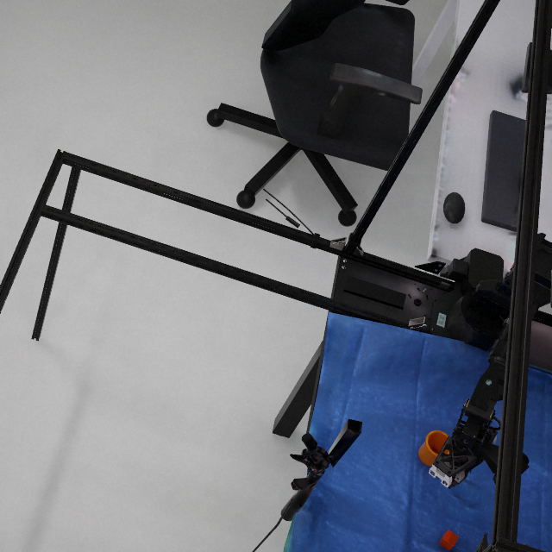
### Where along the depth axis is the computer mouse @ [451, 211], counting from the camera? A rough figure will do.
Approximately 9 feet

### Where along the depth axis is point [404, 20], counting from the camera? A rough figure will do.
Approximately 12 feet

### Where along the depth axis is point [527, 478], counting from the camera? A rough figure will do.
Approximately 8 feet

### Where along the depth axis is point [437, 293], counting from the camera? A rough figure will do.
Approximately 9 feet

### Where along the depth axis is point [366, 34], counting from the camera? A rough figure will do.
Approximately 12 feet

